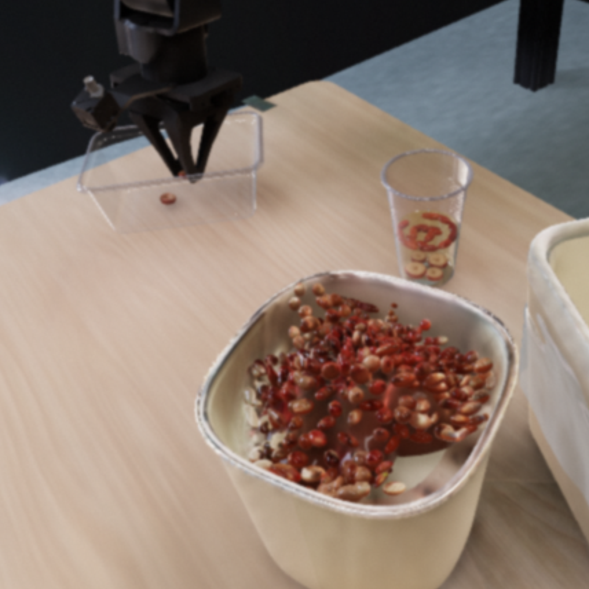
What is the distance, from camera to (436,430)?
0.365 metres

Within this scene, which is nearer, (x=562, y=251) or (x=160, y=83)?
(x=562, y=251)

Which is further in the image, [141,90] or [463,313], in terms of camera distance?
[141,90]

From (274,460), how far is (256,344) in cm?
6.8

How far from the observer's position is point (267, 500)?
1.195 feet

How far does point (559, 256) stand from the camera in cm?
42.3

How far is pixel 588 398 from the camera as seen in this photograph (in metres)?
0.368

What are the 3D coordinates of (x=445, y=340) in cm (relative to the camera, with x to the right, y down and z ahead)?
(8.4, 2.6, 41.8)

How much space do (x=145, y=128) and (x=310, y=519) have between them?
1.420ft

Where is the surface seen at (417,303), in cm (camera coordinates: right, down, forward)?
(7.0, 0.5, 42.6)

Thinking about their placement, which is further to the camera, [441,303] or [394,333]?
[441,303]

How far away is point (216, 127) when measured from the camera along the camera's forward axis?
2.264ft

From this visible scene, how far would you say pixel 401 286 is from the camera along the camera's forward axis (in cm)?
42.6

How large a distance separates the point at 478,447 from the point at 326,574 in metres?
0.119

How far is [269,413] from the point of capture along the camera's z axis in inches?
15.59

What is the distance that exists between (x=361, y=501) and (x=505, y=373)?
95mm

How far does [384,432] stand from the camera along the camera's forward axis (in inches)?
14.04
